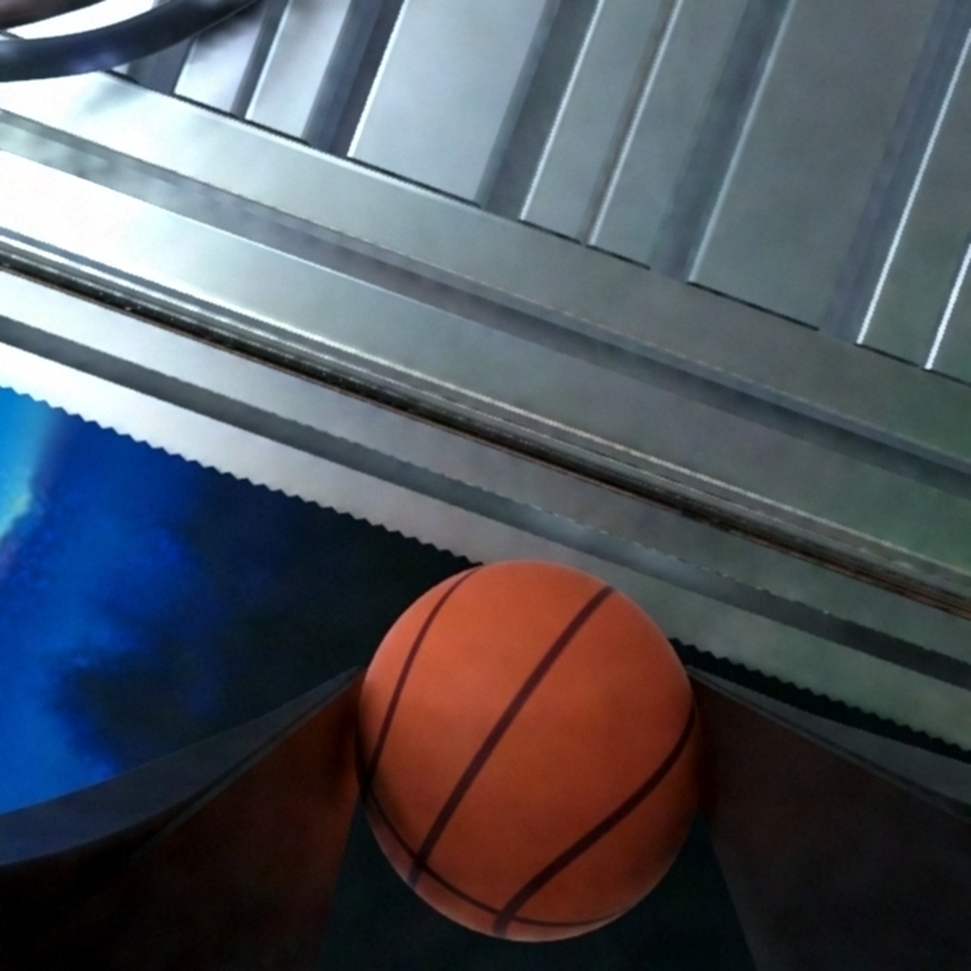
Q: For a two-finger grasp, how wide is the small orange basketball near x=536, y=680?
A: 0.055 m
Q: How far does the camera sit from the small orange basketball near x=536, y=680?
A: 0.082 m
